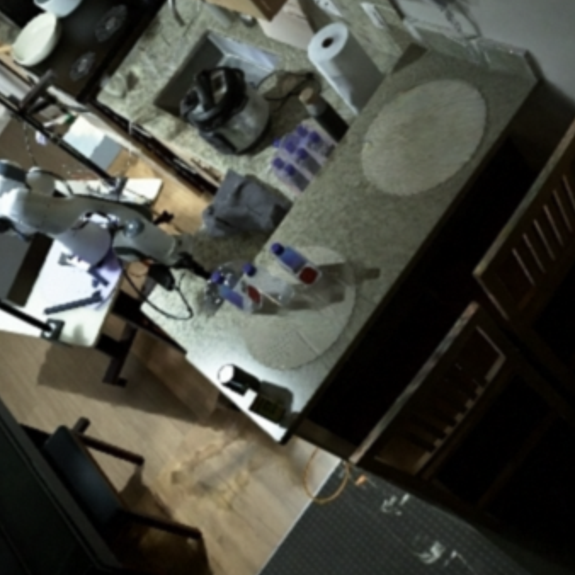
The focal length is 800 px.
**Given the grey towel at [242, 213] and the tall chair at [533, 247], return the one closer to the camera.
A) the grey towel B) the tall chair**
B

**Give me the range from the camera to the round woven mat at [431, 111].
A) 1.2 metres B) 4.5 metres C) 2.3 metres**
C

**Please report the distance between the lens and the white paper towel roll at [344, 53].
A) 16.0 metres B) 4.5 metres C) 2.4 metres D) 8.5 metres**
C

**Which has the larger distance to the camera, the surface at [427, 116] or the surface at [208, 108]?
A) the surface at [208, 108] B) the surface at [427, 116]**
A

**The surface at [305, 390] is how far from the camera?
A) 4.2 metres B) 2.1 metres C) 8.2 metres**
B

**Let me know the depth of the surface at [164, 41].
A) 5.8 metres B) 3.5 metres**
B

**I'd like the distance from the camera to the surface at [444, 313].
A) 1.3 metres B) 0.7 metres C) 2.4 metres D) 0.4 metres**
C

